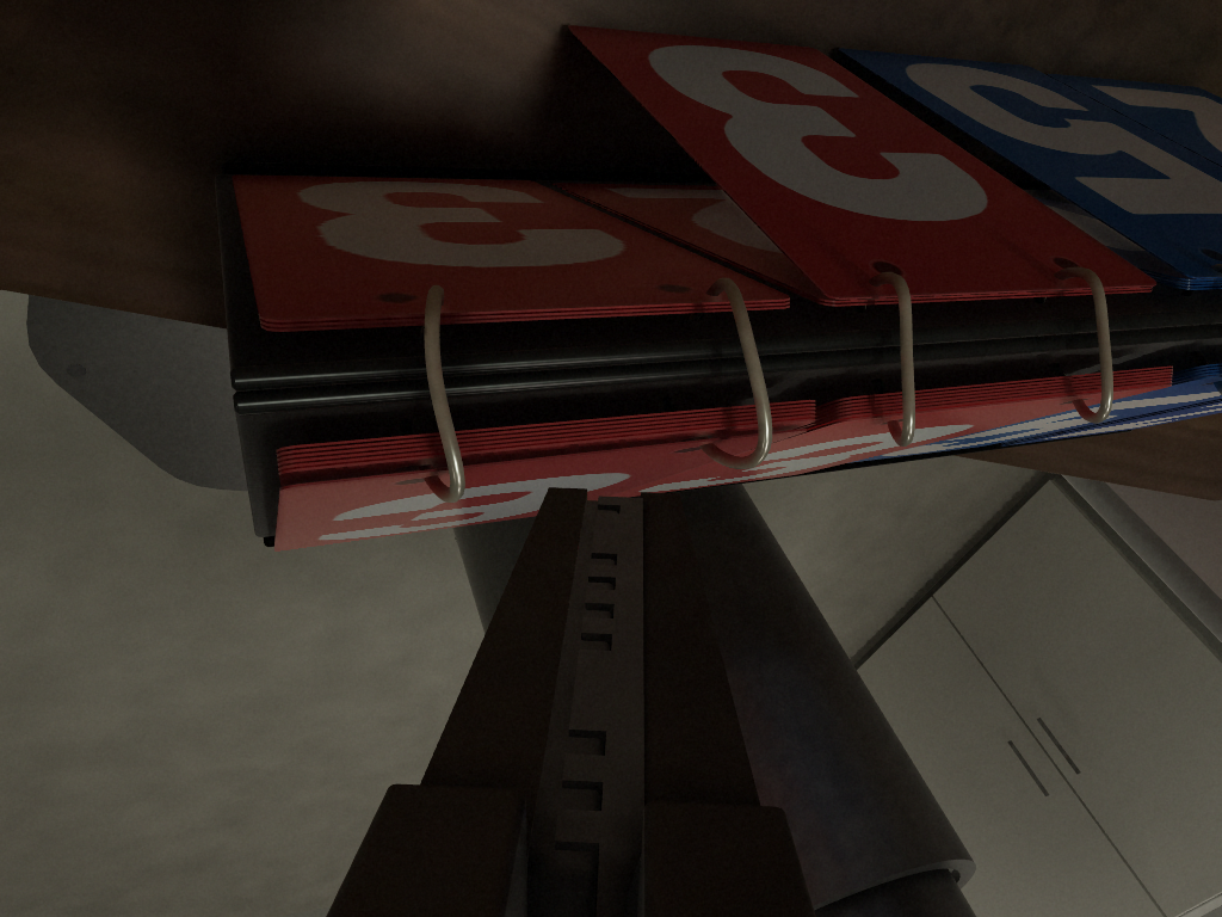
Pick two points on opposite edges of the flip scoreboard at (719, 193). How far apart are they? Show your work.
True size ~ 12.4 cm
Edges: (697, 37), (760, 480)
Apparent size = sqrt((760 - 697)**2 + (480 - 37)**2) = 447 px
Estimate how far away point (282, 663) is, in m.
1.62
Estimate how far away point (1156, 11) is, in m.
0.30
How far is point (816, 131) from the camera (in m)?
0.21
